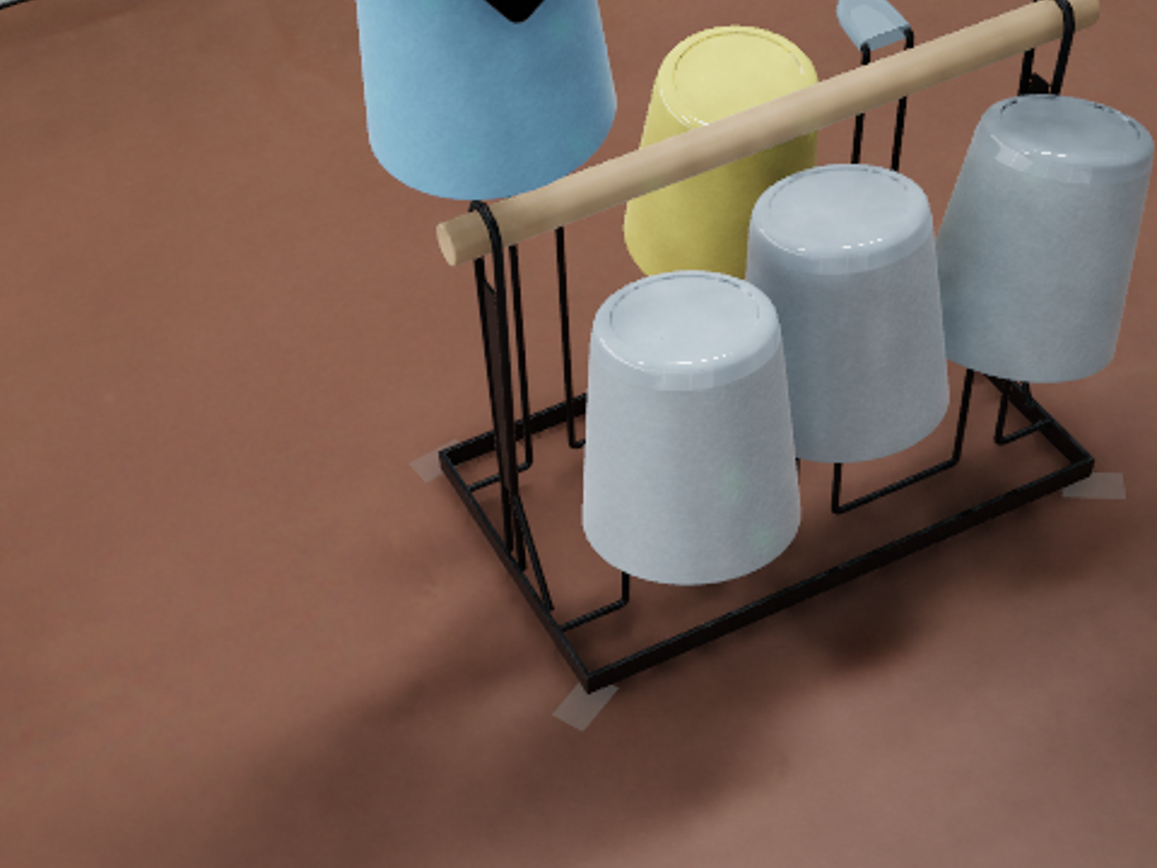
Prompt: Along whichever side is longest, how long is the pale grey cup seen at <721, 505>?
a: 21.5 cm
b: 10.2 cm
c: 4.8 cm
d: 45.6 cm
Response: b

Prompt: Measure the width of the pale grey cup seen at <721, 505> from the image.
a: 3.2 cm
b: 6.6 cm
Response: b

